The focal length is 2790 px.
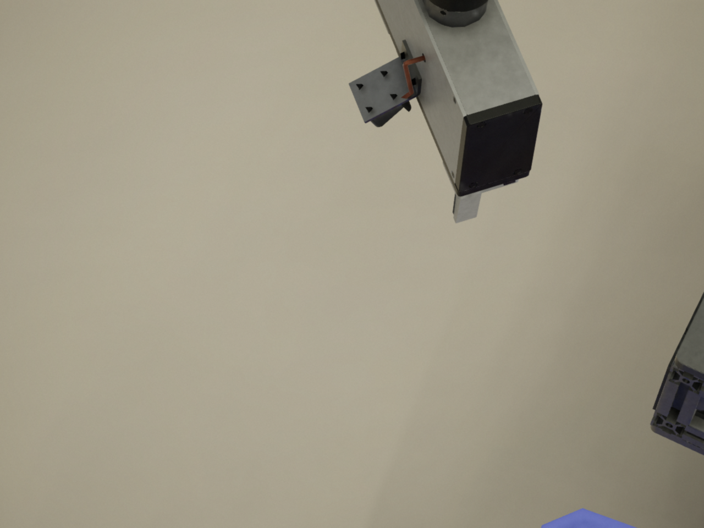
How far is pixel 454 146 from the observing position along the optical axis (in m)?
1.540

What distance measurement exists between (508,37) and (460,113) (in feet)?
0.176

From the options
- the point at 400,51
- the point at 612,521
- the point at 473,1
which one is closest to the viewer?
the point at 473,1

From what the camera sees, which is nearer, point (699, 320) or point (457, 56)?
point (457, 56)

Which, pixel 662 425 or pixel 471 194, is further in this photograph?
pixel 662 425

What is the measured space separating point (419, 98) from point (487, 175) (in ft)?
0.219

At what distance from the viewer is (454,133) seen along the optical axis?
60.34 inches

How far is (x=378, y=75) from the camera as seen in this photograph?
1.596 metres

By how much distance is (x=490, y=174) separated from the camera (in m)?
1.558

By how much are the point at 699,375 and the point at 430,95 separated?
69.4 cm

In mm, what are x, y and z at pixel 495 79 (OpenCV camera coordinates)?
(78, -100, 1510)

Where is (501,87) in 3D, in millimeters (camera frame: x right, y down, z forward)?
(81, -95, 1507)

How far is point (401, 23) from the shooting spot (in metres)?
1.579

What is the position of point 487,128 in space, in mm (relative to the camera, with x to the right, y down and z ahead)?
(73, -73, 1507)

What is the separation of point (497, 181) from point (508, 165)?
0.017 m

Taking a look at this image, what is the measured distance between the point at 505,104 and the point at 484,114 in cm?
1.3

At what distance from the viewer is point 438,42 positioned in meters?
1.519

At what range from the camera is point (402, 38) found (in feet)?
5.208

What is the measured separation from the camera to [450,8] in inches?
59.12

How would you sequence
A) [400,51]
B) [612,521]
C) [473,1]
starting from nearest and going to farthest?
[473,1]
[400,51]
[612,521]

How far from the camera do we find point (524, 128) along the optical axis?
1523 mm

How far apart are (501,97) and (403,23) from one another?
0.315 ft
